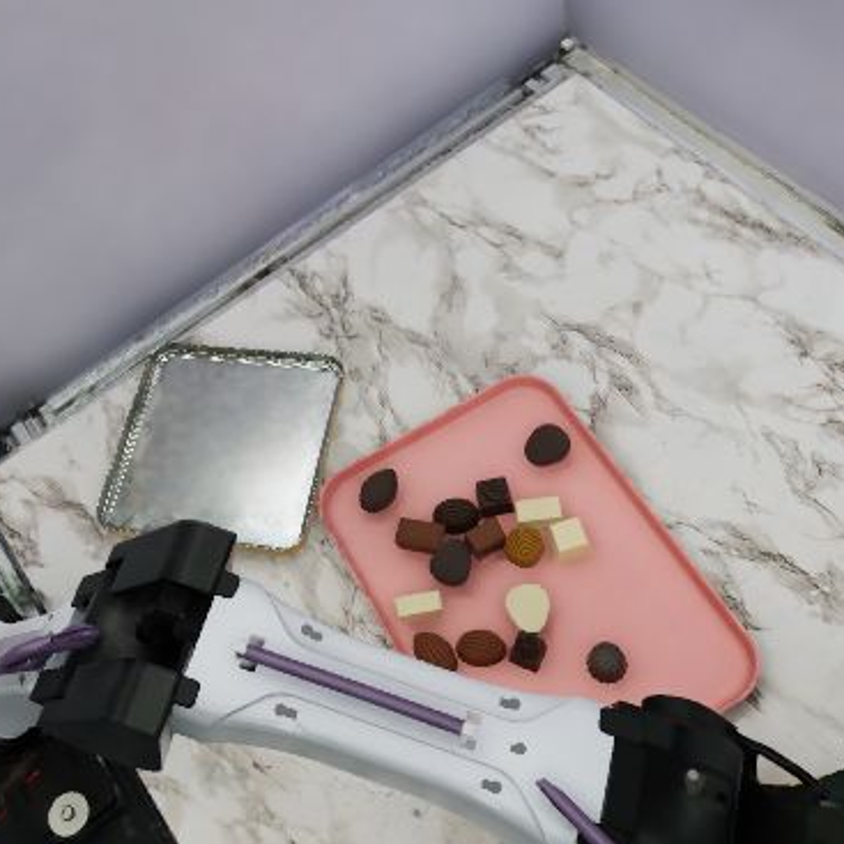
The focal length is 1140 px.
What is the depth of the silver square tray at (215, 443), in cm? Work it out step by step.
True size ≈ 18.8 cm
Endpoints: (122, 431), (326, 458)
Size in pixels = √((326 - 122)² + (458 - 431)²) = 206 px
Distance from the camera = focal length × true size / size in pixels = 1140 × 18.8 / 206 = 104.0 cm
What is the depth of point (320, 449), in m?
0.962
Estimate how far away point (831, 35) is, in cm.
88.4
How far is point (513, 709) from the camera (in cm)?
47.8
